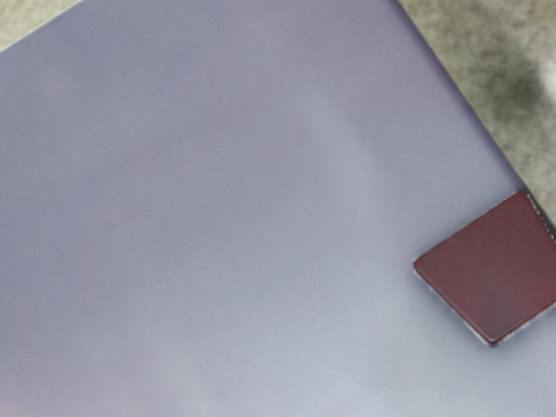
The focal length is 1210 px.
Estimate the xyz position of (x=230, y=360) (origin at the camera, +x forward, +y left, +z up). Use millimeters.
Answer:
(741, 29, -93)

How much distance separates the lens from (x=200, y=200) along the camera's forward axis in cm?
77.0

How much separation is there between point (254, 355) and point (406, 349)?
93 mm

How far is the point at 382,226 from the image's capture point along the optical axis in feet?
2.440

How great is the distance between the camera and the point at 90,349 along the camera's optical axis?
76.0cm

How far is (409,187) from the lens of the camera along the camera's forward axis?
74.6cm

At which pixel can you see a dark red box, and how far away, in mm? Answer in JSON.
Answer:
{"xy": [490, 265], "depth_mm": 703}

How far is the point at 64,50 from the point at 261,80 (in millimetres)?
138

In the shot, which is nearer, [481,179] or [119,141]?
[481,179]

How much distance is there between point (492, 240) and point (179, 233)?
7.81 inches

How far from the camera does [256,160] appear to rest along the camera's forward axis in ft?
2.524

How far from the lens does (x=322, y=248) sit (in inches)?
29.42

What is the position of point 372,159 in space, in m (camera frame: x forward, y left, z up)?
(0.755, -0.059, 0.031)

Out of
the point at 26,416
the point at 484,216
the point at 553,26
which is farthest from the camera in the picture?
the point at 553,26

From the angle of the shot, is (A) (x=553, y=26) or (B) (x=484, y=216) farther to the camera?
(A) (x=553, y=26)

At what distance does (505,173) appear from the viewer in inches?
29.03

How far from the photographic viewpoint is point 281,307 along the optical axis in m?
0.743

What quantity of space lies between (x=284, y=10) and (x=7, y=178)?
8.36 inches
